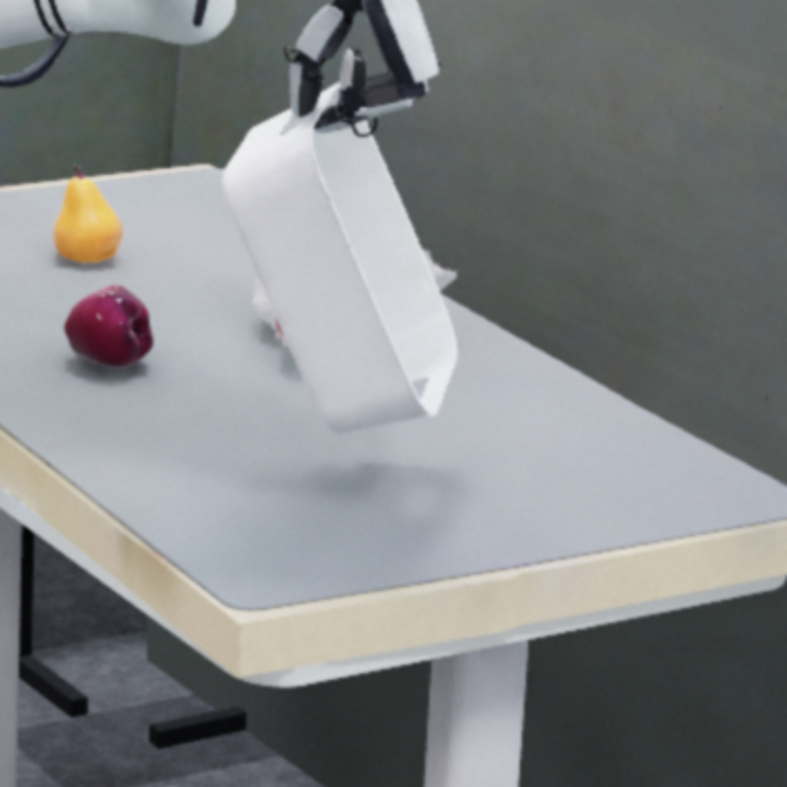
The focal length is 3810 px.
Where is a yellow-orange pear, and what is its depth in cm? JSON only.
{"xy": [74, 236], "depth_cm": 400.9}
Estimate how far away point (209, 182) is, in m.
4.341
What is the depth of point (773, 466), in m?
3.816
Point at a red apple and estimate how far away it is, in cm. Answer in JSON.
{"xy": [97, 329], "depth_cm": 367.9}
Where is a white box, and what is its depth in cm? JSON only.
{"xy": [362, 323], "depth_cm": 329.8}
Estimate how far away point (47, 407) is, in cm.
360.7
